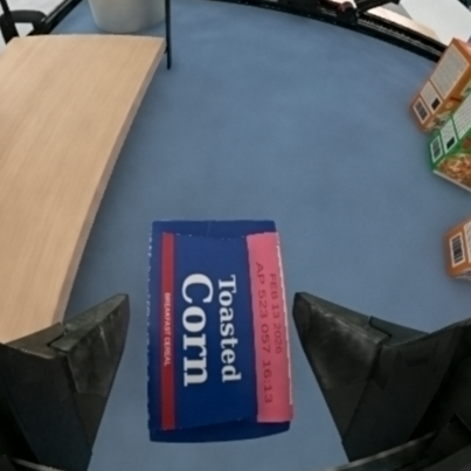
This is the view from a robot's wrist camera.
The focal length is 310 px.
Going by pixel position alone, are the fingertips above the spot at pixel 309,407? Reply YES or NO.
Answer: YES
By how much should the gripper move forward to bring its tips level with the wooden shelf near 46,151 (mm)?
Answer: 114 mm
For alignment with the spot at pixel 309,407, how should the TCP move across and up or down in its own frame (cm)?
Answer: Right 7.3 cm and down 11.2 cm
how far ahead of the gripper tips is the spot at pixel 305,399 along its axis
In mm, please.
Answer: 45 mm
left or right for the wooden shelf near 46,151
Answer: Left
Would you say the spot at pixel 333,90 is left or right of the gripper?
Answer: Right
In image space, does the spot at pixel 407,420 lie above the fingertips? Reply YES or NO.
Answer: NO
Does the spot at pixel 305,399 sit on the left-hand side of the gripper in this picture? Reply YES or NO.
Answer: NO
